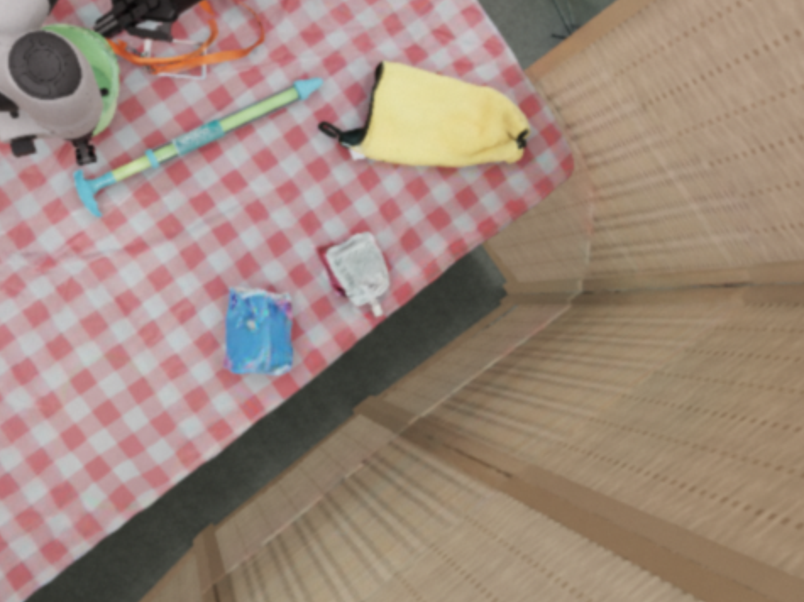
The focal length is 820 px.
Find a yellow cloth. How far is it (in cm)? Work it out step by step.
Position in the image: (400, 103)
Edges: (419, 165), (431, 72)
Size in pixels = sqrt((431 - 419)^2 + (165 - 72)^2) = 94 px
Actual size ≈ 14.9 cm
Depth = focal length * actual size / size in pixels = 820 * 14.9 / 94 = 130.0 cm
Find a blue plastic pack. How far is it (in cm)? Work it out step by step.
Position in the image: (253, 337)
Edges: (256, 373), (262, 289)
Size in pixels = sqrt((262 - 256)^2 + (373 - 289)^2) = 84 px
Actual size ≈ 12.8 cm
Depth = focal length * actual size / size in pixels = 820 * 12.8 / 84 = 125.0 cm
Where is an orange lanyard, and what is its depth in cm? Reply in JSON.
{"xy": [176, 54], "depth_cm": 127.3}
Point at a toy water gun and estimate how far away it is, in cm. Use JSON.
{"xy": [149, 159], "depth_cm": 123.6}
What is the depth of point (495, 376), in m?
1.660
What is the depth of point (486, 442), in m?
1.359
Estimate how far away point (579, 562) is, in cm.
89.8
